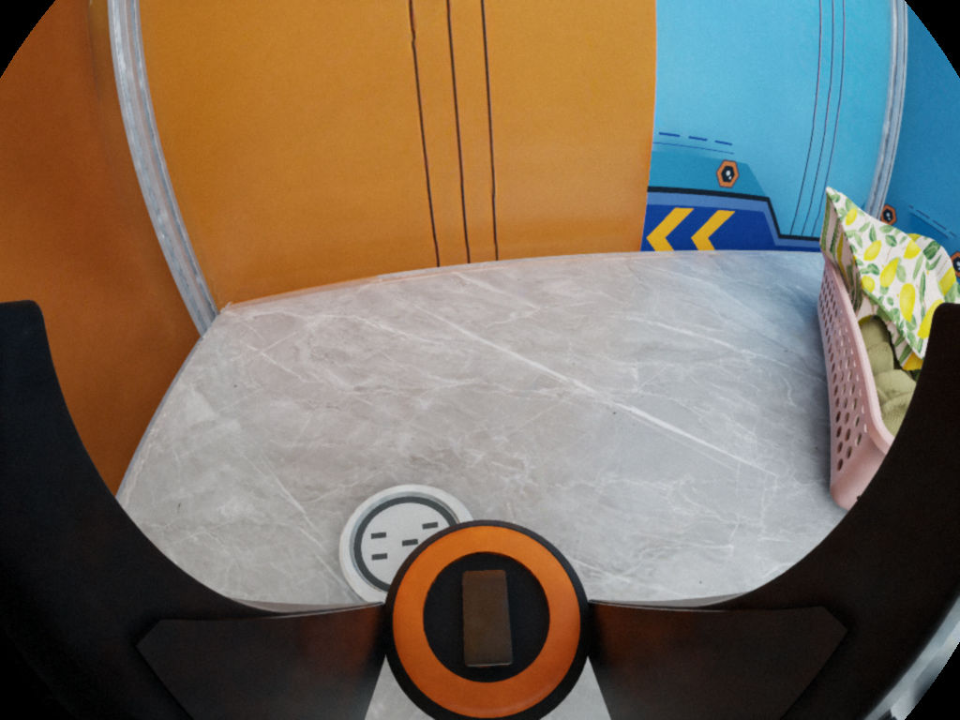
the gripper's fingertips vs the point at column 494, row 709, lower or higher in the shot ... Higher
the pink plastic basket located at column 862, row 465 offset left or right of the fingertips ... Right: 22.6 centimetres
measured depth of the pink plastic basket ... 14.0 centimetres
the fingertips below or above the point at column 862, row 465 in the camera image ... Below
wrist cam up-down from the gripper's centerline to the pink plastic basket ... Up: 0.6 centimetres
